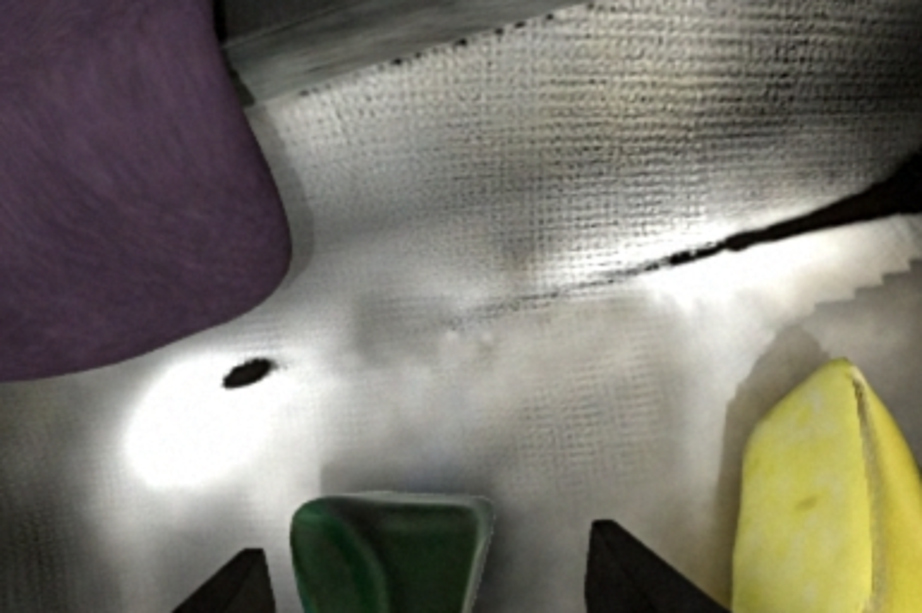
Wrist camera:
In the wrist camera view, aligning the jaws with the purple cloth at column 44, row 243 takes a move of 3.6 inches left and 0.6 inches up.
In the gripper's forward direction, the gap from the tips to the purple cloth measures 3.6 inches.
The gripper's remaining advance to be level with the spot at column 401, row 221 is 5.8 inches.
